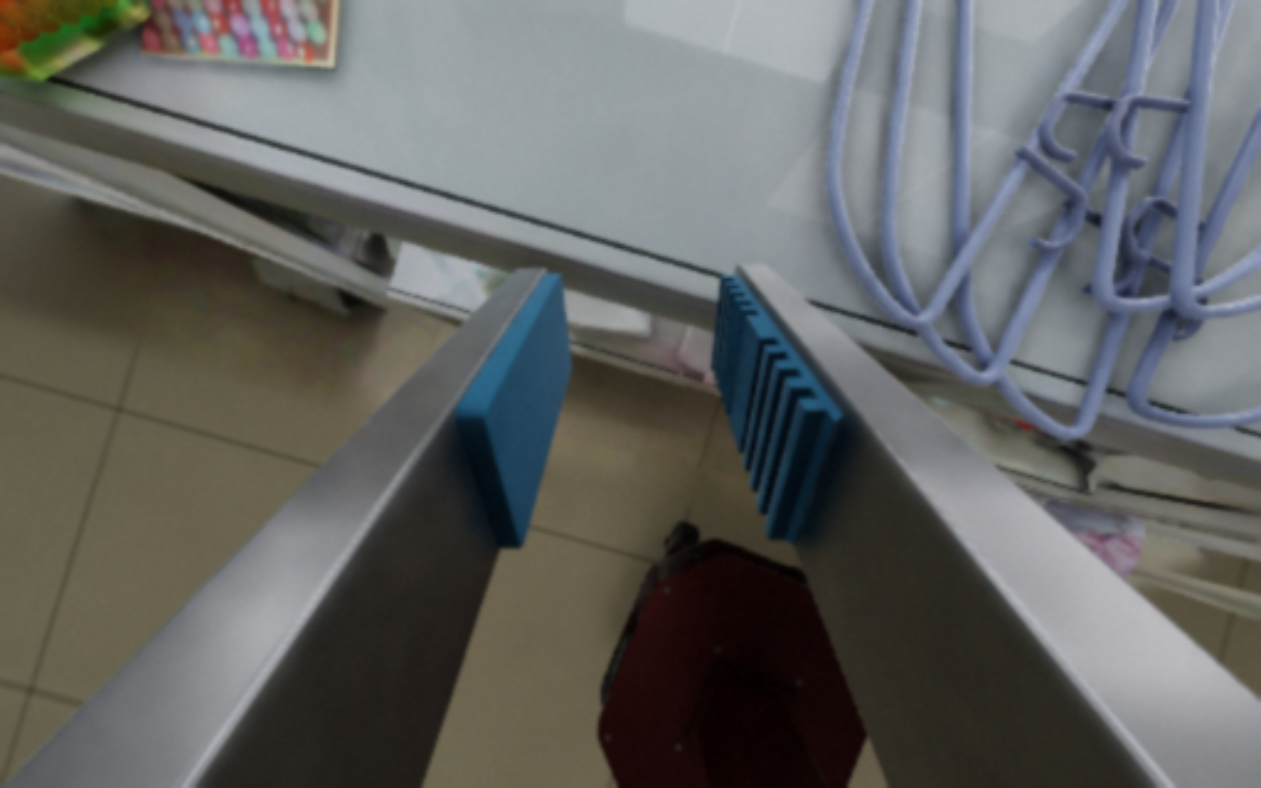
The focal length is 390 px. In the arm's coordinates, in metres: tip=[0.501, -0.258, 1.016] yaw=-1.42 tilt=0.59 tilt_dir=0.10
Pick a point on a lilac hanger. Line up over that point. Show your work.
Lilac hanger: pixel (1193, 131)
Where the gripper would land: (625, 392)
Offset right in the picture ≈ 0.195 m
Offset up in the picture ≈ 0.074 m
Picture right, in the arm's axes = (cos(yaw), sin(yaw)) = (cos(-1.42), sin(-1.42)) = (0.150, -0.989)
Picture up, in the arm's axes = (-sin(yaw), cos(yaw)) = (0.989, 0.150)
Move = offset right × picture right + offset up × picture up = 0.195 × (0.150, -0.989) + 0.074 × (0.989, 0.150) = (0.102, -0.182) m
Goal = tip + move = (0.501, -0.258) + (0.102, -0.182) = (0.603, -0.440) m
Distance to move = √(0.102² + (-0.182)²) = 0.209 m
Lined up before moving (within 0.02 m)? 0.209 ≥ 0.02, so no
